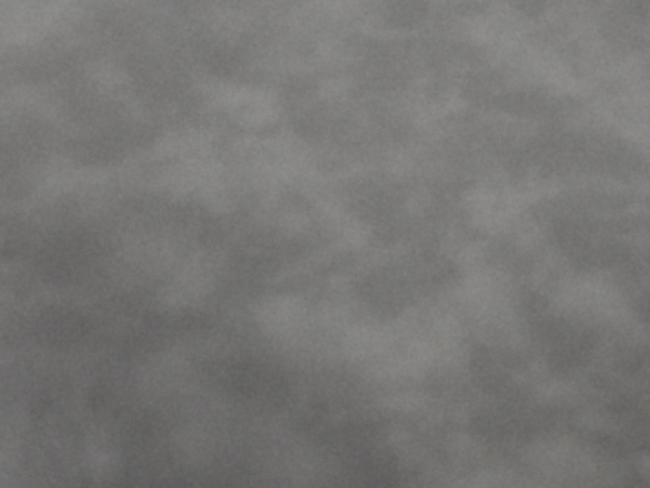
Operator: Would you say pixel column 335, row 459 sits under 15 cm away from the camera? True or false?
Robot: false
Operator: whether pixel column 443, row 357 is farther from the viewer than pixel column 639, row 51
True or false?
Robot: false
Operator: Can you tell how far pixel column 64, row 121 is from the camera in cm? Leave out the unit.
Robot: 34.7
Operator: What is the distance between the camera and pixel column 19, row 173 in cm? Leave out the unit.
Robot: 33.6
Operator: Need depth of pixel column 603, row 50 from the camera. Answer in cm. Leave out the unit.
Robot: 36.4
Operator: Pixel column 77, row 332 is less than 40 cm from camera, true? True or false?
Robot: true
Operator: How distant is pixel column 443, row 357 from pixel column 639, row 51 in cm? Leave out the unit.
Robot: 10.6
